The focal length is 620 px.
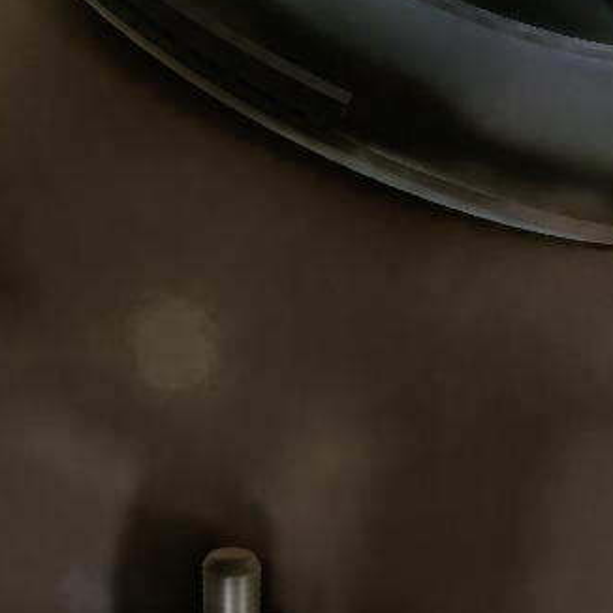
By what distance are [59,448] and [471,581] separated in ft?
0.20

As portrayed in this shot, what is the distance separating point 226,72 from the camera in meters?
0.07

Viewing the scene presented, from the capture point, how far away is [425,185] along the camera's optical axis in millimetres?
69

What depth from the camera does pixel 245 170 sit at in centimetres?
8.0

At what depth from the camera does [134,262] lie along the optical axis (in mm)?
78

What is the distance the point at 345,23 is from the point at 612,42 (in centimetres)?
4.3

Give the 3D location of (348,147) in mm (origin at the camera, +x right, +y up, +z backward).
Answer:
(5, 18, -69)

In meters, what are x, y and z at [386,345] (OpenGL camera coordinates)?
(0.011, -0.005, -0.082)

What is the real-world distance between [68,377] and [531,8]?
0.276 feet

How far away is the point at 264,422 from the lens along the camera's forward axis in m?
0.08

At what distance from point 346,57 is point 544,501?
68mm

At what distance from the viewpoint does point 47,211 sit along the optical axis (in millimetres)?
77

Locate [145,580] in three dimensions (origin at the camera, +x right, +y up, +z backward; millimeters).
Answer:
(-21, -38, -78)

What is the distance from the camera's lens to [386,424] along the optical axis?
0.267ft

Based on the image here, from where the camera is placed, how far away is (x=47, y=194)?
0.252 ft

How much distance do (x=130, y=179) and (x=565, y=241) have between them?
6.1 cm

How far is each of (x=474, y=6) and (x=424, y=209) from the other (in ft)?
0.10

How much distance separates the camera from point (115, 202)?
7.8 cm
